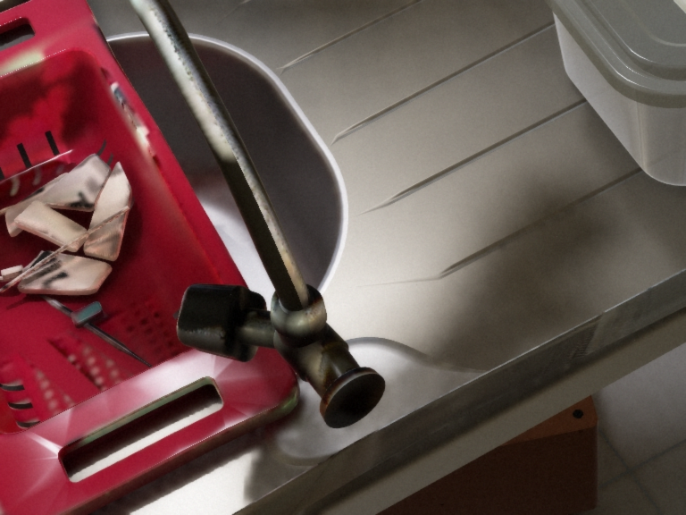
Input: the small teal block at column 95, row 311 further than 1.4 m from cam
[1] Yes [2] No
Output: 2
Input: Depth of the metallic tap spout at column 208, row 99 from the viewer?
[1] 1.080 m [2] 0.711 m [3] 2.492 m [4] 1.641 m
Output: 2
Input: How much distance separates the camera from the tap knob at column 201, row 318?
[1] 0.539 m [2] 0.357 m [3] 0.814 m
Output: 3
